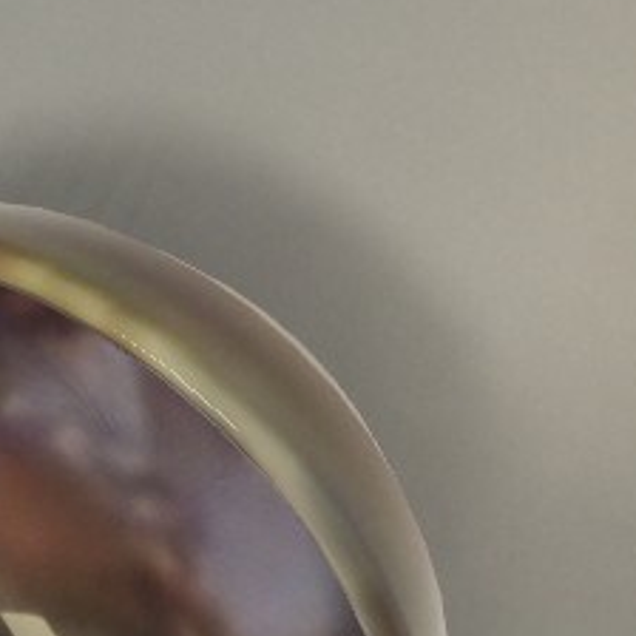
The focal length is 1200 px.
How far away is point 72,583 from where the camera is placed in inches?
6.28

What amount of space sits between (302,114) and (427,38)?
0.65 inches

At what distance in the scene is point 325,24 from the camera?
4.81 inches

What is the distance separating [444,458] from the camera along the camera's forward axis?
13.4cm

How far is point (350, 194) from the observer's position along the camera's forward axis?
0.419 ft

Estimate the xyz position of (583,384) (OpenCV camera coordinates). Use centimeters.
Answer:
(2.8, 0.7, 12.4)

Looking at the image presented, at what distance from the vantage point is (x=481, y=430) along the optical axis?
5.15 inches

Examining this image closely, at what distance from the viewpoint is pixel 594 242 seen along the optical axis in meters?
0.118

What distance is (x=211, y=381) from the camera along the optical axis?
0.314 ft

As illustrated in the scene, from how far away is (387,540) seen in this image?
0.340ft

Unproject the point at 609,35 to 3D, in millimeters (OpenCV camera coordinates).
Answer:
(27, -26, 110)

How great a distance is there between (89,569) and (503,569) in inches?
2.19

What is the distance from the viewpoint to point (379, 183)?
0.413 feet

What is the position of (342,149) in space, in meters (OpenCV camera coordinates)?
(0.003, -0.018, 0.126)
